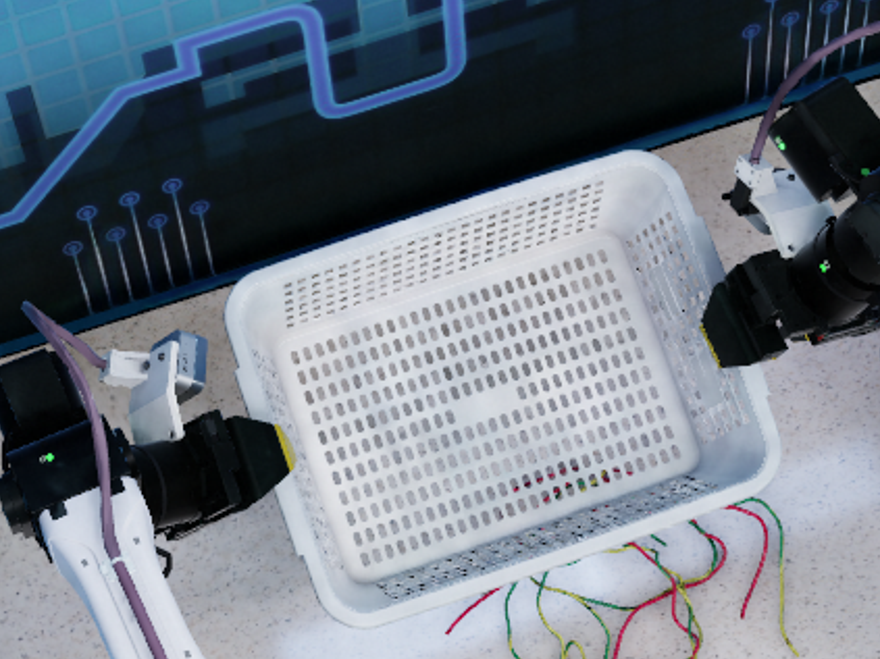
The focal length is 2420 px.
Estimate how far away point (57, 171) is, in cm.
193.3
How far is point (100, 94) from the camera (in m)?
1.881
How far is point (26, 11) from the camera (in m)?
1.785
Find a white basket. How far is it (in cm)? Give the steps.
Location: (263, 323)
Edge pixels: (443, 206), (562, 565)
Apparent size = √((562 − 443)² + (565 − 206)²) = 378 px
Real size ≈ 26.8 cm
Depth = focal length × real size ÷ apparent size = 2420 × 26.8 ÷ 378 = 171.6 cm
